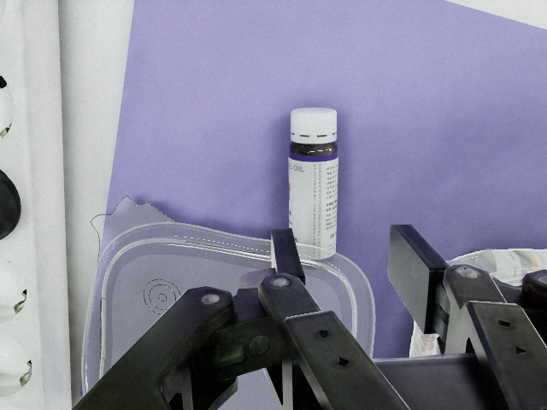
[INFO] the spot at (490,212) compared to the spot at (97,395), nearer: the spot at (97,395)
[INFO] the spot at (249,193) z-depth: 10 in
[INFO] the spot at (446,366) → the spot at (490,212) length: 7 in
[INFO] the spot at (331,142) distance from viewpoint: 9 in
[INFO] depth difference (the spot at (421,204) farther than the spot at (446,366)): 6 in
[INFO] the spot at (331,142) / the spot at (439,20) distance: 3 in
